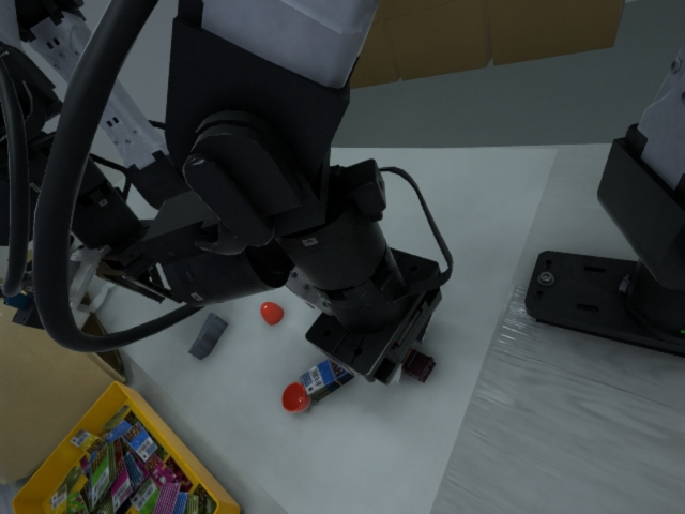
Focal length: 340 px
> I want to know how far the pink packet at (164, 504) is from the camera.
Close to 321 millimeters.
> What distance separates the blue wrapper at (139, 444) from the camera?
The camera is 382 millimeters from the blue wrapper at (139, 444).
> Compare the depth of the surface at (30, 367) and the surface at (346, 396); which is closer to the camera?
The surface at (346, 396) is nearer.
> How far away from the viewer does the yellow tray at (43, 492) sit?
Roughly 388 millimeters from the viewpoint.
